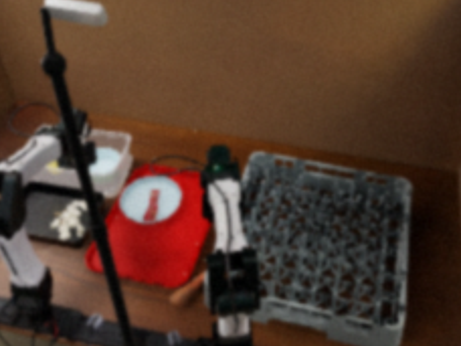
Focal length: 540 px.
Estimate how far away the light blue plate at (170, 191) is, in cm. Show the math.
Actual size ≈ 18.3 cm
Edge pixels: (119, 200), (179, 200)
Apparent size = 179 - 119 = 60 px
Depth = focal length × actual size / apparent size = 540 × 18.3 / 60 = 164.7 cm
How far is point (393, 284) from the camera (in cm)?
146.5
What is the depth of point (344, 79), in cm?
166.5
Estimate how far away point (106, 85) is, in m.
1.915
